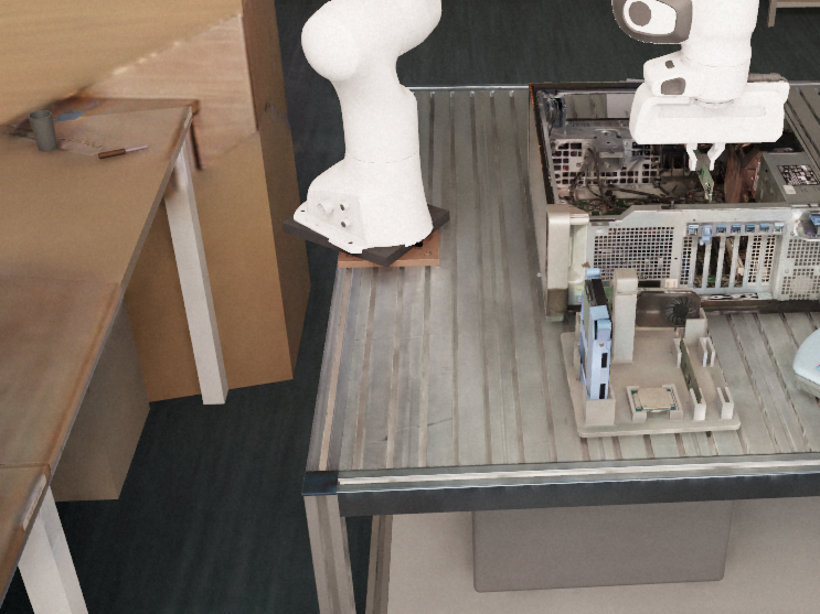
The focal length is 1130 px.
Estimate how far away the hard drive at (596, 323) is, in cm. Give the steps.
Real size ≈ 16.6 cm
Endpoints: (593, 398), (599, 268)
Apparent size = √((599 − 593)² + (398 − 268)²) = 130 px
Depth = focal length × real size / apparent size = 1130 × 16.6 / 130 = 144.3 cm
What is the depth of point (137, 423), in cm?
263.2
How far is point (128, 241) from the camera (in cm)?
192.8
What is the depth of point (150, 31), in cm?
228.0
